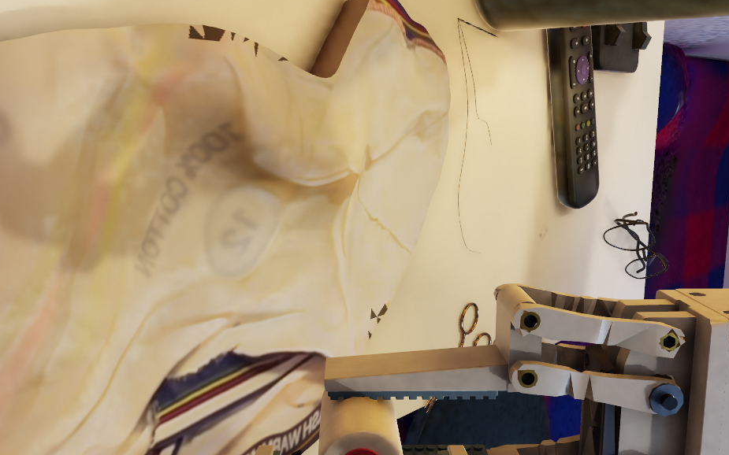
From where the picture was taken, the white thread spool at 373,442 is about 207 mm away.
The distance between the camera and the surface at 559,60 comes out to 627 mm.
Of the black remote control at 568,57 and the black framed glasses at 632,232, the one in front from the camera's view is the black remote control.
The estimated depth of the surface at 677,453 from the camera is 234 mm.
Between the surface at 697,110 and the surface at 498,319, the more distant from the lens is the surface at 697,110.
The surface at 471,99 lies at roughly 563 mm from the camera.
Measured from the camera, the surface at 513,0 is 528 mm away.
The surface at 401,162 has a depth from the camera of 490 mm.
